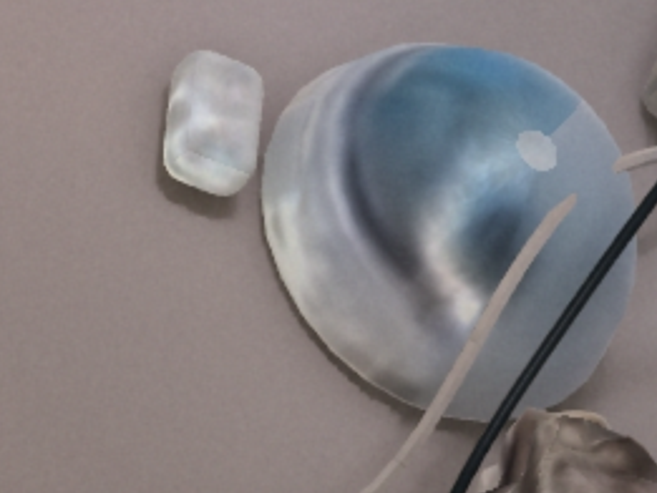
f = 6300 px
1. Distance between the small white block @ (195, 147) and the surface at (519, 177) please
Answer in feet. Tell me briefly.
Roughly 0.3 ft in a straight line.
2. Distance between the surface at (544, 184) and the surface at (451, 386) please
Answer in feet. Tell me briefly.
Roughly 0.2 ft in a straight line.
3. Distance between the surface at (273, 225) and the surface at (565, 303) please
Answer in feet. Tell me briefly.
Roughly 0.3 ft in a straight line.
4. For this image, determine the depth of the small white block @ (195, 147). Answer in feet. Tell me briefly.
Roughly 5.4 ft.
